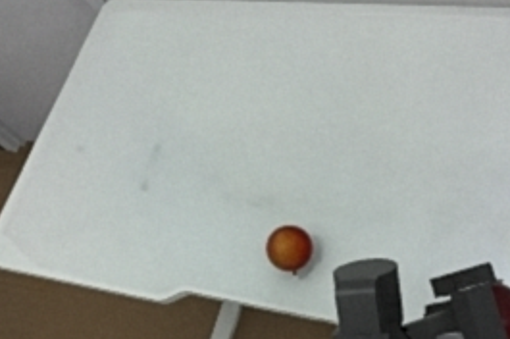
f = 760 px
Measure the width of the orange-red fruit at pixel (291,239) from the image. 2.9 inches.
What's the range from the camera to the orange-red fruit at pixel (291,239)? 44.0 inches.
